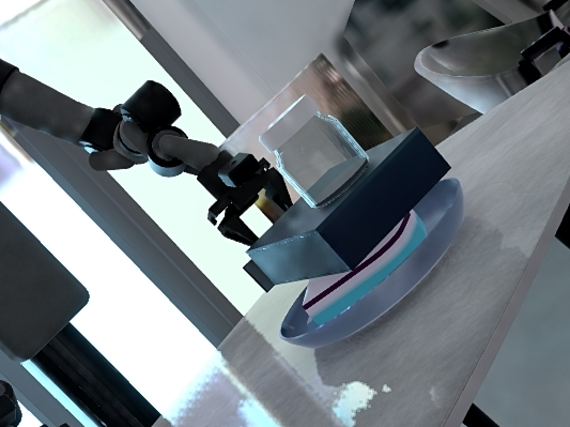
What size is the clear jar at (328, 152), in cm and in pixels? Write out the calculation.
Physical span ~ 7.8 cm
Edge pixels: (292, 186), (350, 134)
Span in pixels = sqrt((350 - 292)**2 + (186 - 134)**2) = 78 px
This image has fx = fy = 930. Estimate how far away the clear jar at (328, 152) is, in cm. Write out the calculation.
Distance = focal length * physical span / span in pixels = 930 * 7.8 / 78 = 93.0 cm
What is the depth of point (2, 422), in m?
1.038
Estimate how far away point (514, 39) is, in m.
2.474
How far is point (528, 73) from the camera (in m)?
2.069
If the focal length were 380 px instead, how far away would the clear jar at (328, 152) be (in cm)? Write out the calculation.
Distance = focal length * physical span / span in pixels = 380 * 7.8 / 78 = 38.0 cm
